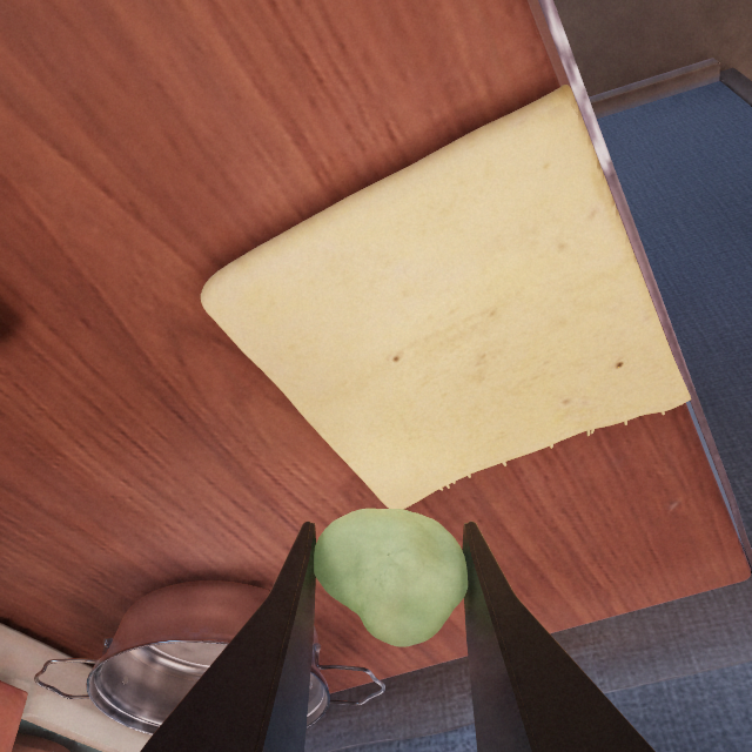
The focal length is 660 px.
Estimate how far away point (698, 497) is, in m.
0.24
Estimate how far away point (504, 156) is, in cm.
14.6
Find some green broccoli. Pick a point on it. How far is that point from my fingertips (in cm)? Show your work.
Where the fingertips would meet: at (391, 540), depth: about 16.9 cm
Green broccoli: at (398, 599), depth: about 15.1 cm
Ahead = object depth - fingertip depth = 15.1 - 16.9 = -1.8 cm
Right of the fingertips: about 0.1 cm
Down from the fingertips: about 0.9 cm
Total distance = sqrt(ahead^2 + right^2 + down^2) = sqrt((-1.8)^2 + 0.1^2 + 0.9^2) = 2.0 cm
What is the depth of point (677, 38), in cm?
80.3
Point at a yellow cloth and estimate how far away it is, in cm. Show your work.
Position in the image: (393, 320)
Opposite edges: (298, 411), (629, 241)
Span in the image = sqrt((629 - 298)^2 + (411 - 241)^2) = 372 px
Real span: about 10.1 cm
Depth = focal length * real span / span in the image = 660 * 10.1 / 372 = 17.9 cm
